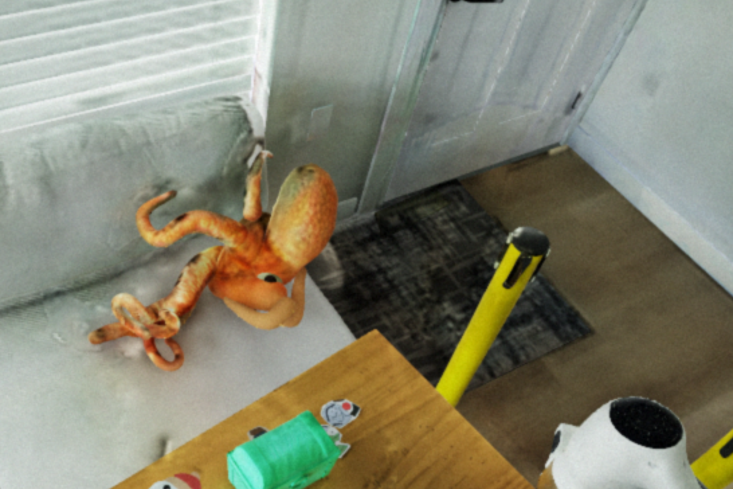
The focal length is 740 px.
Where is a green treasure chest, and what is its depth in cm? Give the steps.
Location: (283, 461)
Opposite edges: (236, 487), (327, 435)
Size in pixels = √((327 − 236)² + (487 − 435)²) = 105 px
Real size ≈ 14.8 cm
Depth = focal length × real size / size in pixels = 740 × 14.8 / 105 = 104.3 cm
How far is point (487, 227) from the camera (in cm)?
275.2
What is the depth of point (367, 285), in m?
2.52
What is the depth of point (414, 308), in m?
2.48
